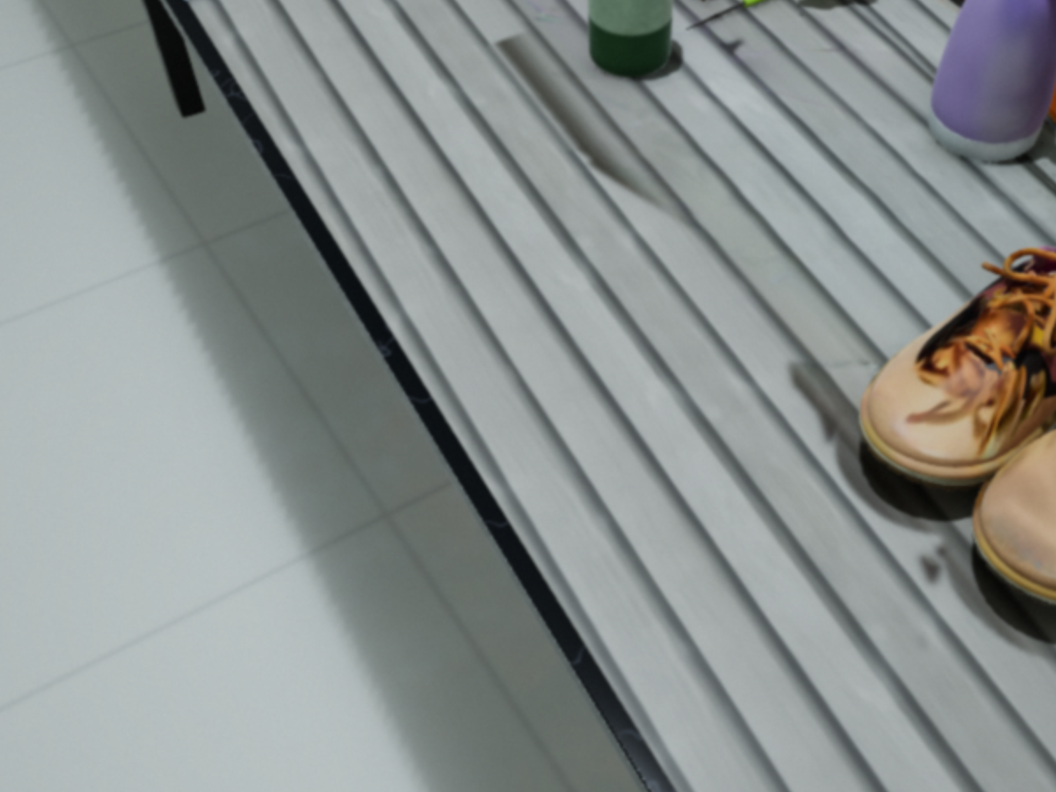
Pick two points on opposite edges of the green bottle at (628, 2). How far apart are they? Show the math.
Real size: about 6.2 cm
Edges: (587, 2), (671, 2)
Size in pixels = 671 - 587 = 84 px
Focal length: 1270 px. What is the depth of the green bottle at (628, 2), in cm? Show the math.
Distance from the camera = focal length * real size / size in pixels = 1270 * 6.2 / 84 = 93.7 cm
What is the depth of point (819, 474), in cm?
74.2
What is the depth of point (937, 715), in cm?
64.9
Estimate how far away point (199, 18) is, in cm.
100.2
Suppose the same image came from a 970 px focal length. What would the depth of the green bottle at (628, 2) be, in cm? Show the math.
Distance from the camera = focal length * real size / size in pixels = 970 * 6.2 / 84 = 71.6 cm
